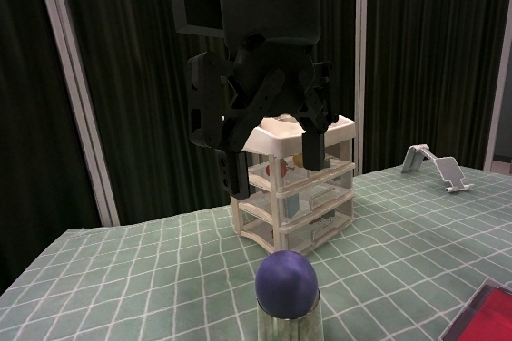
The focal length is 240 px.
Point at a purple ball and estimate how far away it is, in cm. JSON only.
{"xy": [292, 298], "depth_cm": 21.0}
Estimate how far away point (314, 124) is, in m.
0.235
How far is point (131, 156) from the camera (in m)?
0.651
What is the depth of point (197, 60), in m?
0.151
